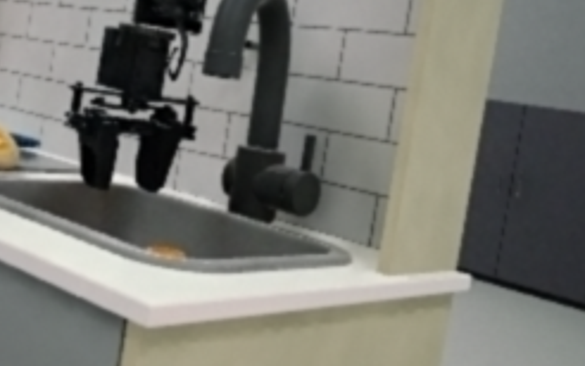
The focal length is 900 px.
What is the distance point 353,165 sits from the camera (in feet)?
2.128

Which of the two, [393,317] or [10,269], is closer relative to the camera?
[10,269]

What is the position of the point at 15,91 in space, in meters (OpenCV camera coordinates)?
(-0.288, -0.095, 0.907)

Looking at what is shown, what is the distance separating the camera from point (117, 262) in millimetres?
443

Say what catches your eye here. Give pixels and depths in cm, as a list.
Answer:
- tap lever (303,188): 63.1 cm
- tap spout (224,39): 55.7 cm

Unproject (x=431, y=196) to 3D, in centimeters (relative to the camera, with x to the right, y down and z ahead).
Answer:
(8.3, 0.7, 56.2)

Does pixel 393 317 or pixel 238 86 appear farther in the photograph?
pixel 238 86

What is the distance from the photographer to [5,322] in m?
0.451

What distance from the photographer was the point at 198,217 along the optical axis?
657 millimetres

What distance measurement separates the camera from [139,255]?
454 mm

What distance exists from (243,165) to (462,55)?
0.579 feet

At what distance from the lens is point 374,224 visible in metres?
0.637

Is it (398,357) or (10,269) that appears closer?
(10,269)

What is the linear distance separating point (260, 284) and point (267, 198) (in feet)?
0.618

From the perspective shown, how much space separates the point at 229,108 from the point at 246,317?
12.12 inches

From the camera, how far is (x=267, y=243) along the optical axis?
615 millimetres

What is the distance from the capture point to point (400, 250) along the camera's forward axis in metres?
0.545

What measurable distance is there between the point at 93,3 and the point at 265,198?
0.313 metres
